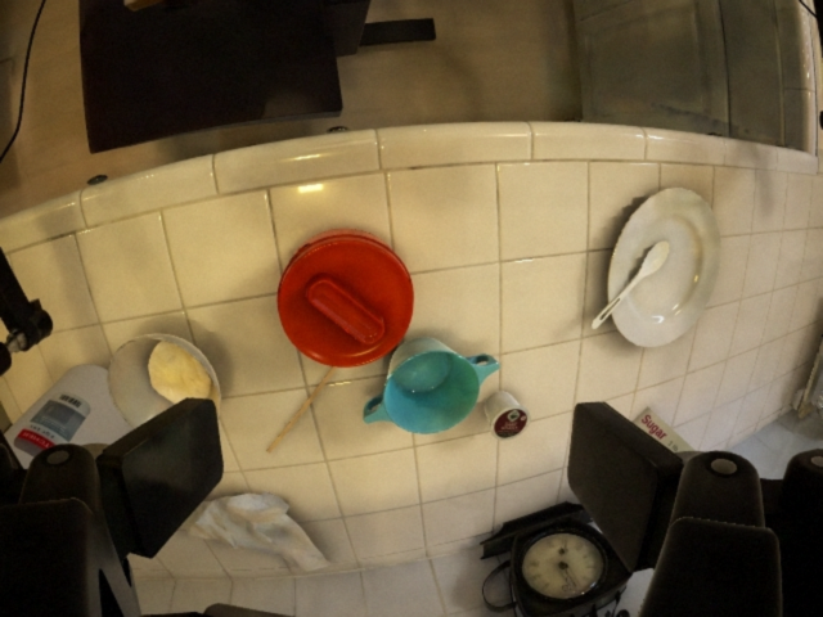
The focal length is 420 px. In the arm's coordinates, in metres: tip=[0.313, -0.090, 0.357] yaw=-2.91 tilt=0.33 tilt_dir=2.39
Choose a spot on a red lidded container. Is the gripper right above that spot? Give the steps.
Red lidded container: at (363, 296)
Where the gripper would land: (346, 223)
Error right in the picture ≈ 0.011 m
Error up in the picture ≈ -0.055 m
Picture right, in the arm's axes = (cos(yaw), sin(yaw)) = (cos(-2.91), sin(-2.91)) = (-0.973, -0.230)
Picture up, in the arm's axes = (-sin(yaw), cos(yaw)) = (0.230, -0.973)
Move = error right × picture right + error up × picture up = 0.011 × (-0.973, -0.230) + (-0.055) × (0.230, -0.973) = (-0.023, 0.051) m
New position = tip + move = (0.313, -0.090) + (-0.023, 0.051) = (0.290, -0.039) m
Length of the move = √((-0.023)² + 0.051²) = 0.056 m
Lined up (within 0.02 m)? 0.056 ≥ 0.02, so no
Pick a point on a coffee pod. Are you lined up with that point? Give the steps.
Coffee pod: at (497, 409)
Where the gripper would land: (346, 223)
Error right in the picture ≈ 0.157 m
Error up in the picture ≈ -0.207 m
Picture right, in the arm's axes = (cos(yaw), sin(yaw)) = (cos(-2.91), sin(-2.91)) = (-0.973, -0.230)
Picture up, in the arm's axes = (-sin(yaw), cos(yaw)) = (0.230, -0.973)
Move = error right × picture right + error up × picture up = 0.157 × (-0.973, -0.230) + (-0.207) × (0.230, -0.973) = (-0.200, 0.165) m
New position = tip + move = (0.313, -0.090) + (-0.200, 0.165) = (0.113, 0.075) m
Length of the move = √((-0.200)² + 0.165²) = 0.259 m
Lined up (within 0.02 m)? 0.259 ≥ 0.02, so no
